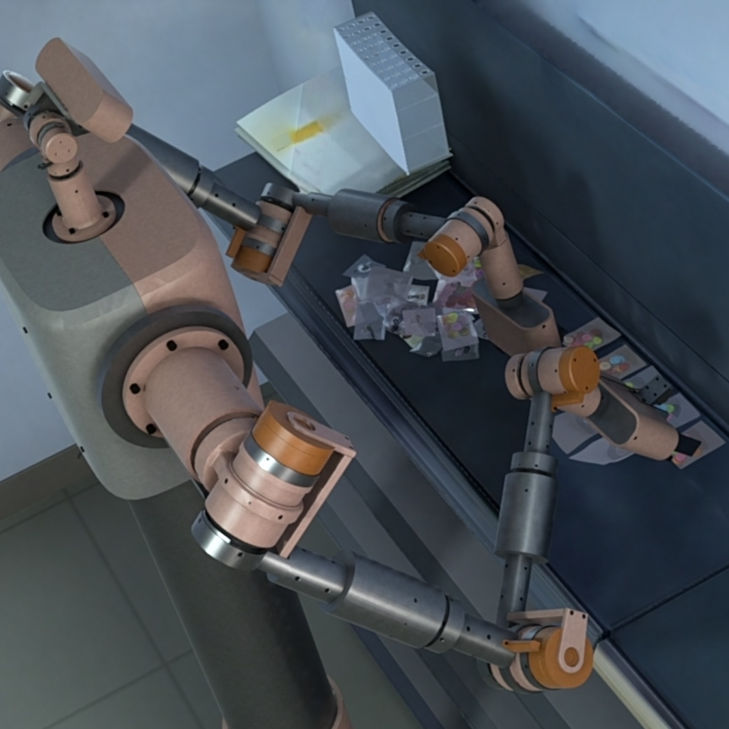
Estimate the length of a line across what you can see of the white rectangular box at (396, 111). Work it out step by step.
Actual span: about 25.4 cm
Edges: (376, 14), (410, 172)
Span in the image = sqrt((410 - 376)^2 + (172 - 14)^2) = 162 px
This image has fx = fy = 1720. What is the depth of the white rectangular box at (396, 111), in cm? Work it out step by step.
Distance from the camera = focal length * actual span / span in the image = 1720 * 25.4 / 162 = 269.7 cm
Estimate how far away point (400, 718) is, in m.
3.408
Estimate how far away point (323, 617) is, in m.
3.629
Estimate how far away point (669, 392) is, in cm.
207.9
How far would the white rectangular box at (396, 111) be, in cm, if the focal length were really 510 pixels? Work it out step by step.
Distance from the camera = focal length * actual span / span in the image = 510 * 25.4 / 162 = 80.0 cm
